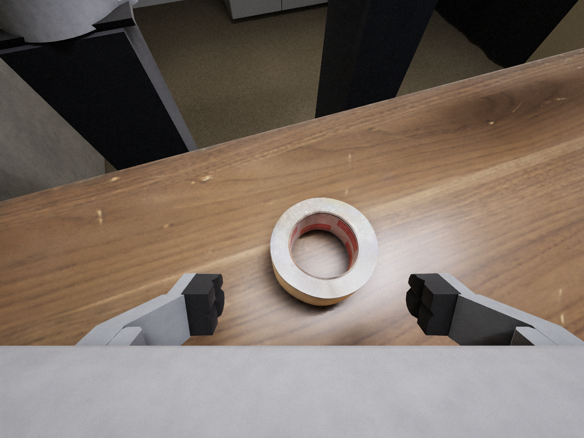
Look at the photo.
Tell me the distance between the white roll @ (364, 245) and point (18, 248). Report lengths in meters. About 0.245 metres.
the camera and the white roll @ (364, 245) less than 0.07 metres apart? No
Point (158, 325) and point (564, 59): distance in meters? ~0.470 metres
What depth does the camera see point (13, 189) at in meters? Approximately 0.730 metres.
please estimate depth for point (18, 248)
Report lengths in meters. About 0.175 metres from the camera.
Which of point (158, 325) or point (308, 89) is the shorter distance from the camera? Point (158, 325) is closer.
